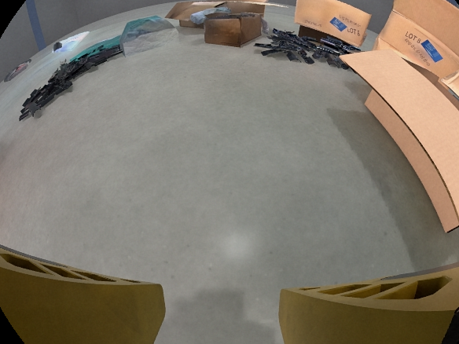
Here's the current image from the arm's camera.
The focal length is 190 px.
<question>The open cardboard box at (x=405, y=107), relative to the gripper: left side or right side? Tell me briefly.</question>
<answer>Hmm, right.</answer>
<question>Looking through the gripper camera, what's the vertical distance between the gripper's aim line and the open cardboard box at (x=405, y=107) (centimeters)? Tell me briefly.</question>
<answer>The open cardboard box at (x=405, y=107) is 14.4 cm up.</answer>
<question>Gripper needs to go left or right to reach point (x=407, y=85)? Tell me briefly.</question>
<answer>Right.</answer>
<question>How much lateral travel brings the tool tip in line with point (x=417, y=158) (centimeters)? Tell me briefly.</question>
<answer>Estimate: 32.0 cm to the right.</answer>
